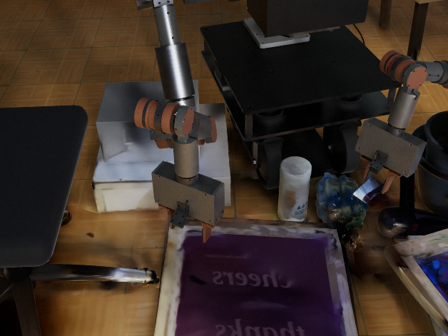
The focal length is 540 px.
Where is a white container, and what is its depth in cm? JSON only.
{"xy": [296, 210], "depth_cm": 158.4}
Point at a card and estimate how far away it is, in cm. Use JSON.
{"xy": [369, 193], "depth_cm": 130.5}
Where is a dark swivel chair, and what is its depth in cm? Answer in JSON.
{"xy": [32, 175], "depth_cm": 108.7}
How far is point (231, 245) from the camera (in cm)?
150.7
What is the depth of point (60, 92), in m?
2.231
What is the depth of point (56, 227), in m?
1.015
